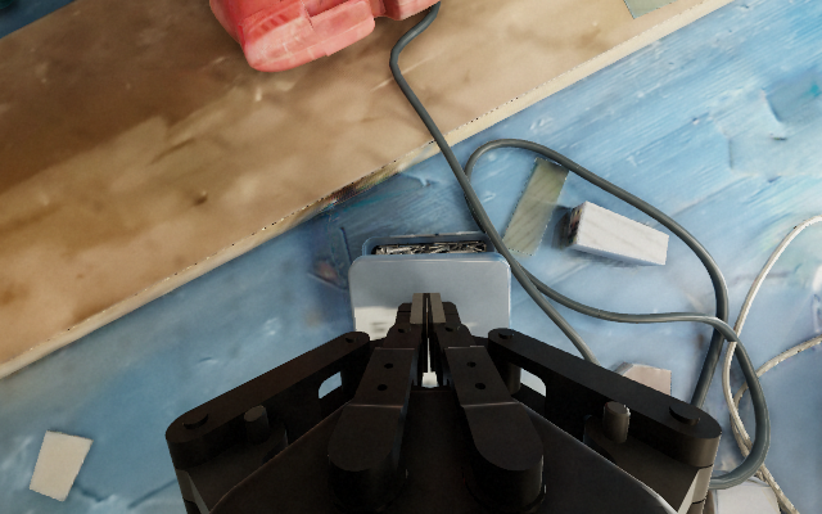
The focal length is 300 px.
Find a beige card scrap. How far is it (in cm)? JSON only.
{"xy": [62, 459], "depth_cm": 22.8}
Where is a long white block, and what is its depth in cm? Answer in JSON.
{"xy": [638, 248], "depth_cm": 20.3}
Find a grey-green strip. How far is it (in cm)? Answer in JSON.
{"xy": [524, 222], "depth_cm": 22.7}
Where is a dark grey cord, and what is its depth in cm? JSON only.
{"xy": [480, 215], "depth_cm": 19.8}
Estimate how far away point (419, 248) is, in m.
0.220
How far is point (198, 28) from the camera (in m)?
0.235
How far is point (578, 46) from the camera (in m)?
0.217
